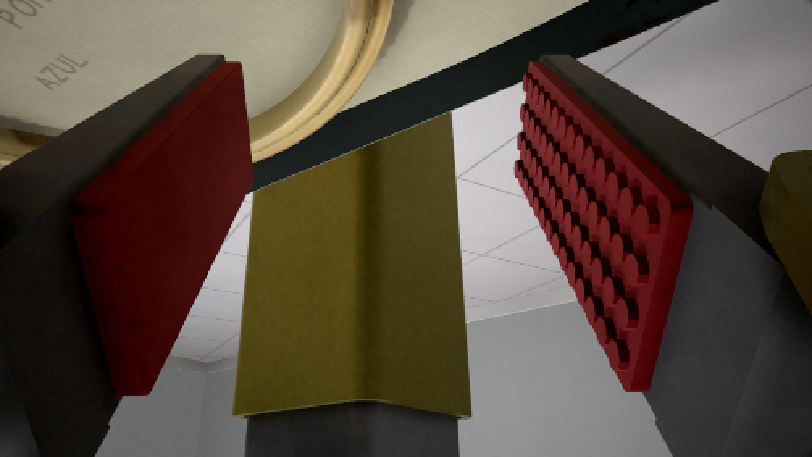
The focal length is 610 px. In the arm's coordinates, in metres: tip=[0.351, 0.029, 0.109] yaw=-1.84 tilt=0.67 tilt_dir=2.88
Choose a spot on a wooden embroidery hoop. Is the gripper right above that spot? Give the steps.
Wooden embroidery hoop: at (313, 112)
Where the gripper would land: (382, 5)
Gap right in the image ≈ -0.016 m
Gap up in the image ≈ -0.036 m
Image right, in the arm's axes = (cos(yaw), sin(yaw)) = (cos(-1.84), sin(-1.84)) = (-0.266, -0.964)
Image up, in the arm's axes = (-sin(yaw), cos(yaw)) = (0.964, -0.266)
Move = gap right × image right + gap up × image up = -0.016 × (-0.266, -0.964) + (-0.036) × (0.964, -0.266) = (-0.030, 0.025) m
New position = tip + move = (0.351, 0.029) + (-0.030, 0.025) = (0.321, 0.054) m
Distance to move = √((-0.030)² + 0.025²) = 0.039 m
Lined up (within 0.02 m)? 0.039 ≥ 0.02, so no
